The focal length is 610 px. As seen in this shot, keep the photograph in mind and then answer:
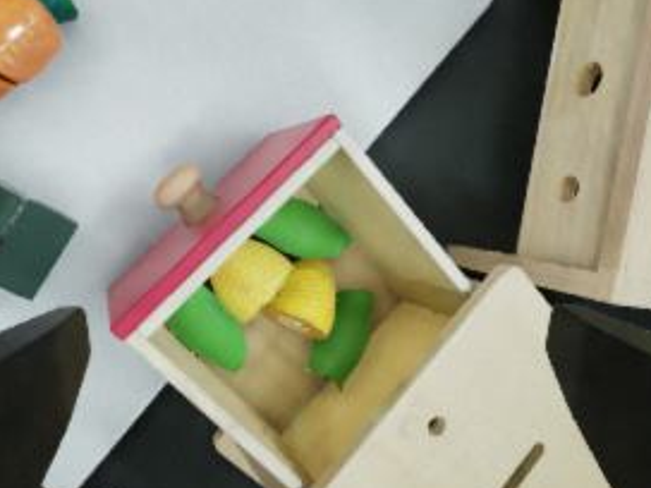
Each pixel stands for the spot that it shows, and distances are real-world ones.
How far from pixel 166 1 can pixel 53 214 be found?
0.116 metres

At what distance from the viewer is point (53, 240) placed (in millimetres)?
247

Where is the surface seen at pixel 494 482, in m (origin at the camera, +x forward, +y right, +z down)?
(0.264, 0.075, 0.105)

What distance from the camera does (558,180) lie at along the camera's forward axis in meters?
0.299

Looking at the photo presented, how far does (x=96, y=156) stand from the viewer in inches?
11.20

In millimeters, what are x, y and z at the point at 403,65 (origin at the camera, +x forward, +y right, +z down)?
(340, 44, -99)

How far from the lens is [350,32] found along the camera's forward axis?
1.071 feet

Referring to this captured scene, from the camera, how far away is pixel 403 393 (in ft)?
0.793

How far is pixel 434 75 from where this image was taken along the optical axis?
1.175 feet

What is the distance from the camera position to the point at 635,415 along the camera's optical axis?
90mm

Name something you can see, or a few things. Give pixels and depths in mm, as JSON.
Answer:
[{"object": "orange toy vegetable", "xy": [5, 44], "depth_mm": 237}]

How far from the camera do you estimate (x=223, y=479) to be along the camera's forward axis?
0.334 meters
